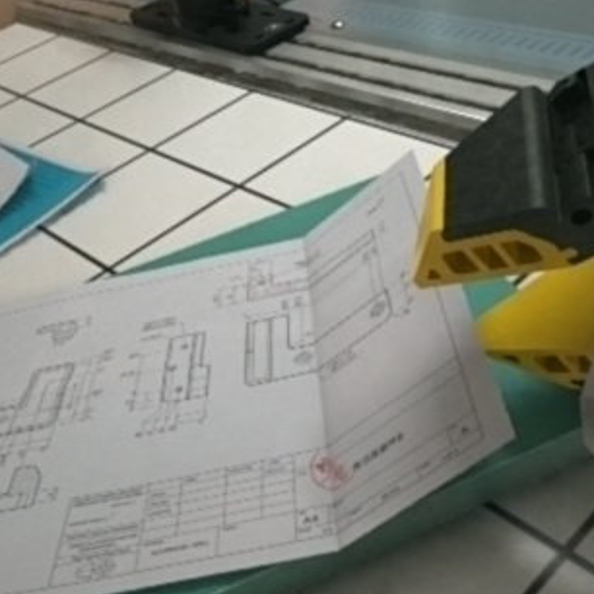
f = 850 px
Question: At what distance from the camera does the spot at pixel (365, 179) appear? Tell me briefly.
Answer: About 0.510 m from the camera.

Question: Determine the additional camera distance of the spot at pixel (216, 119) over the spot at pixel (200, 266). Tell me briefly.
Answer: Around 0.165 m deeper.

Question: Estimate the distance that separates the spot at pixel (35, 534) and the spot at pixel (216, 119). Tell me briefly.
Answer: Just about 0.373 m.

